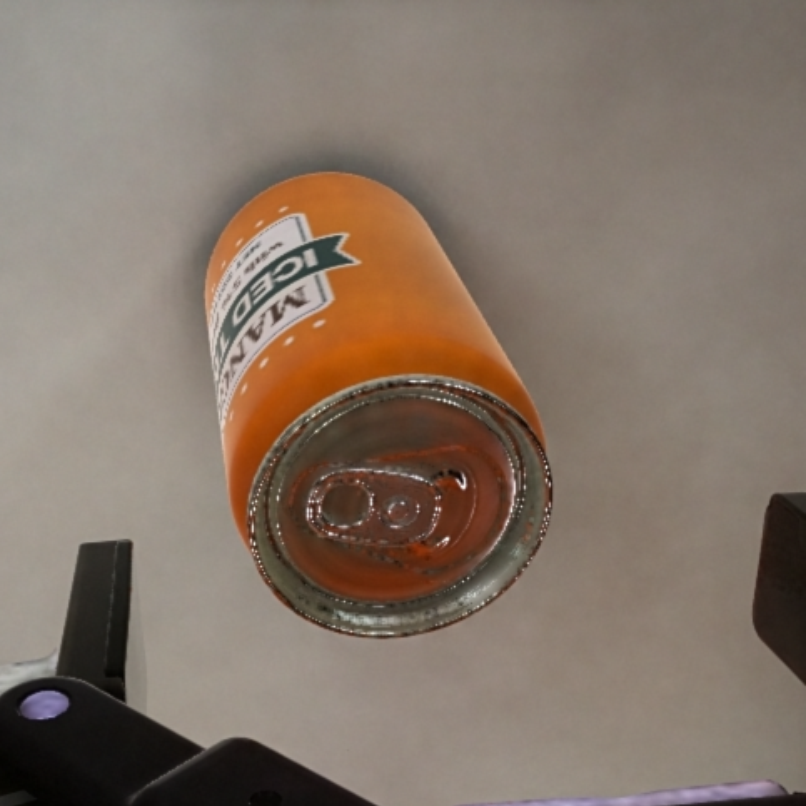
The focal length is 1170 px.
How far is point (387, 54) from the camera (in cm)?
25.5
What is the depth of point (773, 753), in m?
0.39
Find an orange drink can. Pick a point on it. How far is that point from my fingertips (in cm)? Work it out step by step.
Where the fingertips would meet: pixel (431, 541), depth: about 17.1 cm
Orange drink can: pixel (339, 304), depth: about 20.3 cm
Ahead = object depth - fingertip depth = 20.3 - 17.1 = 3.2 cm
Right of the fingertips: about -1.2 cm
Down from the fingertips: about -4.1 cm
Distance = sqrt(ahead^2 + right^2 + down^2) = sqrt(3.2^2 + (-1.2)^2 + (-4.1)^2) = 5.3 cm
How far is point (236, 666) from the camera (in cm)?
34.9
